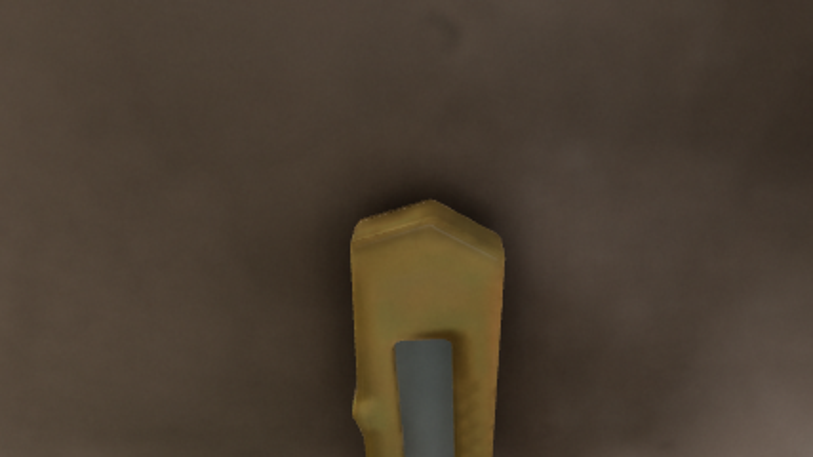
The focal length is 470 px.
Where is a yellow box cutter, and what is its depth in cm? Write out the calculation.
Position in the image: (425, 370)
Endpoints: (359, 429), (492, 429)
Size in pixels = 492 - 359 = 133 px
Physical size ≈ 2.3 cm
Distance from the camera = focal length * physical size / size in pixels = 470 * 2.3 / 133 = 8.1 cm
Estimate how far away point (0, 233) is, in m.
0.07
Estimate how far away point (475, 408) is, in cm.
7.9
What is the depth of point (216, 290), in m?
0.08
